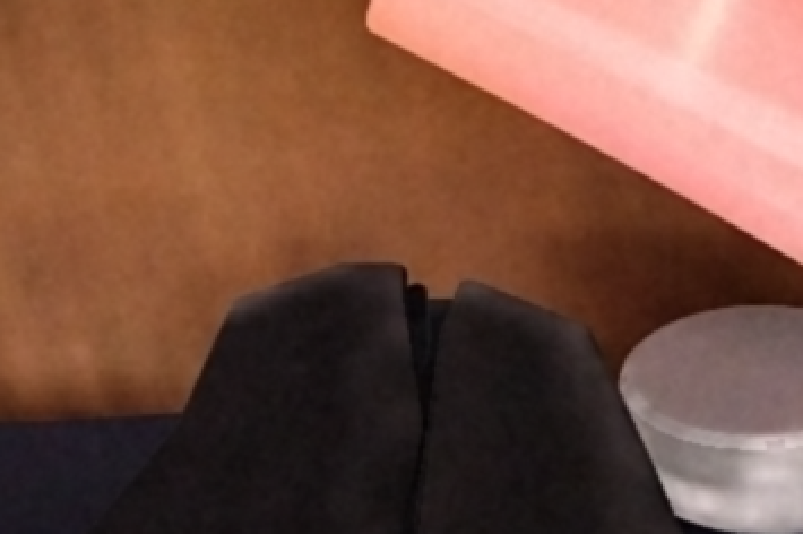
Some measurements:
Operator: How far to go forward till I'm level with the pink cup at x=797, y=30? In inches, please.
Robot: Roughly 1.9 in.
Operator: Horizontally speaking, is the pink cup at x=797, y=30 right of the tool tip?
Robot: yep
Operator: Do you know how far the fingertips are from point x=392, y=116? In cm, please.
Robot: The fingertips are 9.0 cm from point x=392, y=116.
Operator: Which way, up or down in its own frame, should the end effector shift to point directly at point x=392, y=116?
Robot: Move down.
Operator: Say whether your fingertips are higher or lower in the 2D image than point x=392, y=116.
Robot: The fingertips are lower in the 2D image.
